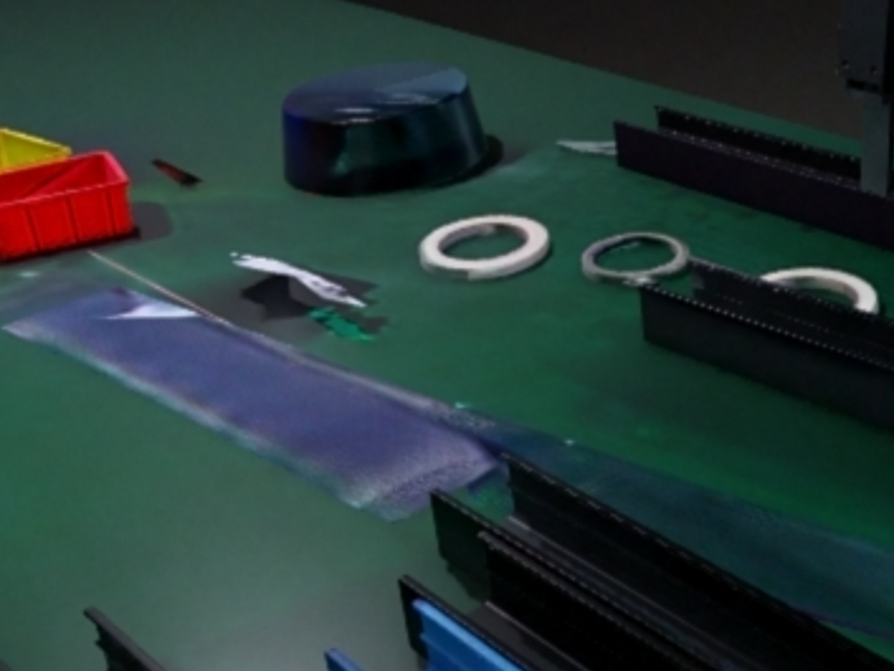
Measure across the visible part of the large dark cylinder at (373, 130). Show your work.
True size ≈ 19.0 cm
Edge pixels: (281, 142), (478, 117)
Size in the image = sqrt((478 - 281)^2 + (142 - 117)^2) = 199 px
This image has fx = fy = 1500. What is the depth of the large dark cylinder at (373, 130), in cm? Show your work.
Distance = focal length * true size / size in the image = 1500 * 19.0 / 199 = 143.2 cm
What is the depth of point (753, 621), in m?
0.748
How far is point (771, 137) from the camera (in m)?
1.323
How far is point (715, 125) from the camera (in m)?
1.378
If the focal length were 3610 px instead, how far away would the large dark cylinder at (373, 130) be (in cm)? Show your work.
Distance = focal length * true size / size in the image = 3610 * 19.0 / 199 = 344.7 cm
